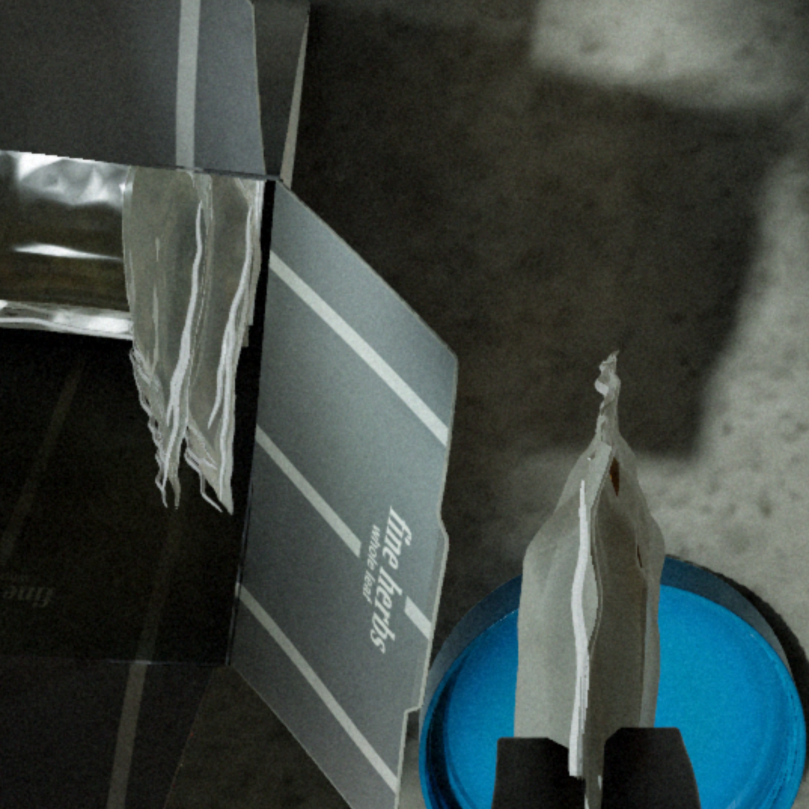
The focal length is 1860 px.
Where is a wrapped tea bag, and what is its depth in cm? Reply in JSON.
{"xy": [591, 532], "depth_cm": 13.9}
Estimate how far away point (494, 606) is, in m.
0.440
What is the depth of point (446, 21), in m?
0.407
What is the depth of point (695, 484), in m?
0.445
